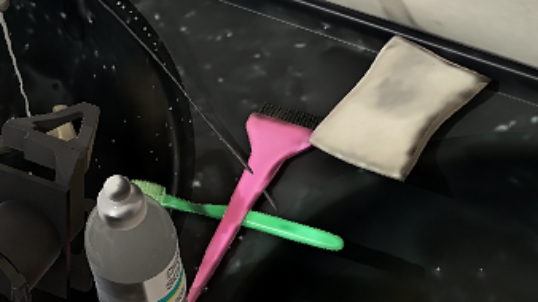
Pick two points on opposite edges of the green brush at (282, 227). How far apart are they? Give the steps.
Actual span ≈ 8.0 cm
Opposite edges: (246, 217), (343, 245)
Span in pixels = √((343 - 246)² + (245 - 217)²) = 101 px
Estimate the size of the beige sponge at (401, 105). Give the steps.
Actual span ≈ 11.6 cm
Opposite edges: (353, 164), (442, 57)
Span in pixels = √((442 - 353)² + (164 - 57)²) = 139 px
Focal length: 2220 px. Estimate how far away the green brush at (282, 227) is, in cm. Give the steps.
Distance from the camera = focal length × actual span / span in pixels = 2220 × 8.0 / 101 = 175.8 cm
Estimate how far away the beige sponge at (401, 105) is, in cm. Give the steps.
Distance from the camera = focal length × actual span / span in pixels = 2220 × 11.6 / 139 = 185.3 cm
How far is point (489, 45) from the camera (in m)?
1.766
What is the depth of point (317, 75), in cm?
181.9
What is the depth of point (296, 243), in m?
1.773
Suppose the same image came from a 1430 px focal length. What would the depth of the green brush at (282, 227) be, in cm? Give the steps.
Distance from the camera = focal length × actual span / span in pixels = 1430 × 8.0 / 101 = 113.3 cm
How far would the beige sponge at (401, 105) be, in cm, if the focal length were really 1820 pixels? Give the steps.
Distance from the camera = focal length × actual span / span in pixels = 1820 × 11.6 / 139 = 151.9 cm
